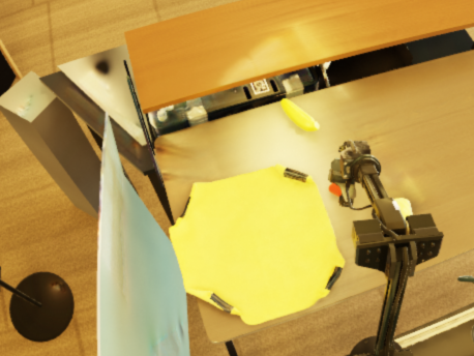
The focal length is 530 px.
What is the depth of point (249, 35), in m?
1.094
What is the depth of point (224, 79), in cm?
104.0
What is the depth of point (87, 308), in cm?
163.8
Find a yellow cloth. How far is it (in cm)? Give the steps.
Pixel: (271, 244)
Edge pixels: (180, 268), (329, 221)
Size in the image = √((329 - 180)² + (268 - 221)²) = 156 px
True size ≈ 29.9 cm
Depth = focal length · true size / size in the image = 530 · 29.9 / 156 = 101.6 cm
